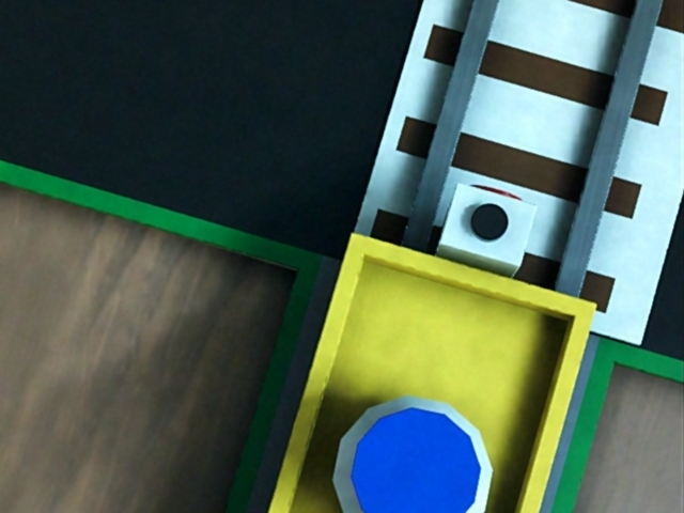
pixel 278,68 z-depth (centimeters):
50.2
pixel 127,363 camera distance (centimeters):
49.8
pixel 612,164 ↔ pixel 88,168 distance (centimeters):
12.8
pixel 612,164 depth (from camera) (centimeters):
48.8
